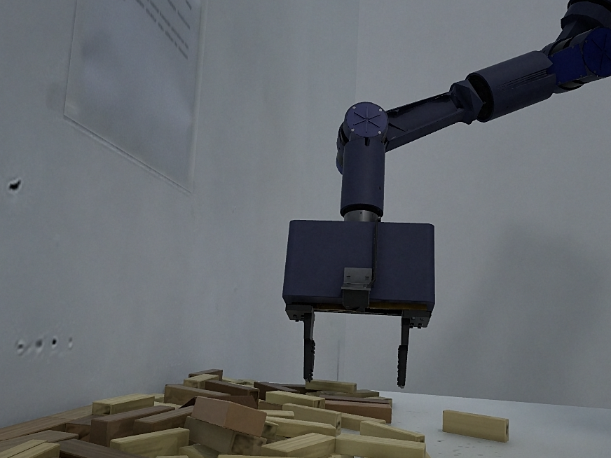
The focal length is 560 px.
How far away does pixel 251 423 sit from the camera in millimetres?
291

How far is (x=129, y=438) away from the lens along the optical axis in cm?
30.1

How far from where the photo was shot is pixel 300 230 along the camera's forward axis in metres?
0.58

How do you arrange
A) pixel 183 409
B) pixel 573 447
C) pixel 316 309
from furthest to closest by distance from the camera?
pixel 316 309 → pixel 573 447 → pixel 183 409

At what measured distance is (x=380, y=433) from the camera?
1.235 ft

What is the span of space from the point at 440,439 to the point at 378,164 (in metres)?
0.29

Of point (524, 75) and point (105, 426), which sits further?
point (524, 75)

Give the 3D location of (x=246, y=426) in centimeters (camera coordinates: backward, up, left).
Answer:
(-29.0, -10.3, 3.0)

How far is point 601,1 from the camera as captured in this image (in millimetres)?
796

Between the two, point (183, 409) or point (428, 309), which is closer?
point (183, 409)

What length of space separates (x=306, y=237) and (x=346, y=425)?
199mm

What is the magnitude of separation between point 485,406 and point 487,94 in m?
0.37

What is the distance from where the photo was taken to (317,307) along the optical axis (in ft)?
1.85

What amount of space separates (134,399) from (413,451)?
0.662 feet

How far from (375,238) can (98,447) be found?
341 millimetres

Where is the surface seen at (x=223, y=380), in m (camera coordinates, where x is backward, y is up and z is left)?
(-0.656, -0.179, 0.096)

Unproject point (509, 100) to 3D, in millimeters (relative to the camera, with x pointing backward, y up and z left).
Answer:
(-697, 158, -250)

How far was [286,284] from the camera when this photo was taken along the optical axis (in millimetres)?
559

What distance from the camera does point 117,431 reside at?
323 mm

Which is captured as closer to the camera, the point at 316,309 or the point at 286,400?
the point at 286,400

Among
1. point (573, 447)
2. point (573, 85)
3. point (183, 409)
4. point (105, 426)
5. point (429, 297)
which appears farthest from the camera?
point (573, 85)

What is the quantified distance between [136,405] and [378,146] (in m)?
0.37

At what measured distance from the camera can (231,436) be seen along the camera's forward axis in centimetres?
30.0
